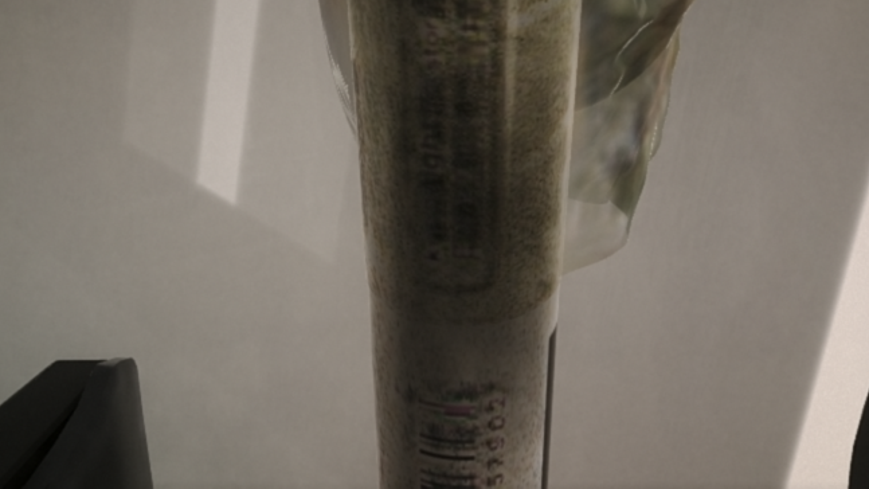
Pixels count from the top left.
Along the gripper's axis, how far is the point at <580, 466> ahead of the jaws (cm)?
About 9.2 cm.

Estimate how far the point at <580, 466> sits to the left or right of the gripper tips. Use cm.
Close to 2.0 cm right.

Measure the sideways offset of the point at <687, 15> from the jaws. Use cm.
My estimate is 3.3 cm right.

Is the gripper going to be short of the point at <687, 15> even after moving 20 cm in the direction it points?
No

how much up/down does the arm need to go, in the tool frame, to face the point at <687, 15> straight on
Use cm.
Go 1.0 cm up.

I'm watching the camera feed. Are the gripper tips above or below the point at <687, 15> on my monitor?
In the photo, the gripper tips are below the point at <687, 15>.

